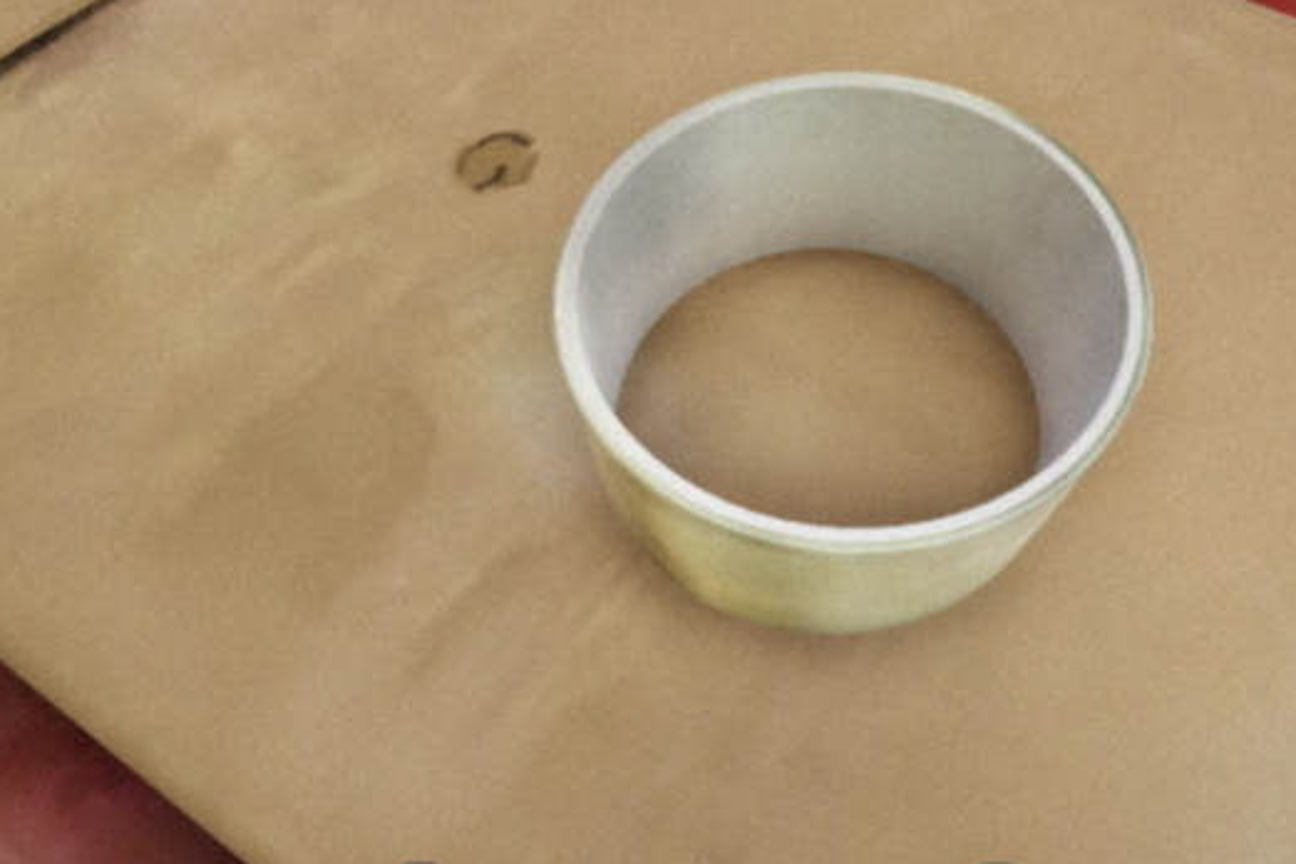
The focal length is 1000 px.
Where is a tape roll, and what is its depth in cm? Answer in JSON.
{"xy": [952, 187], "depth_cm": 18.3}
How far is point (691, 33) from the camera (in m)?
0.25
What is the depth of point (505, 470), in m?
0.19
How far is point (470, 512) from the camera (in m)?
0.18
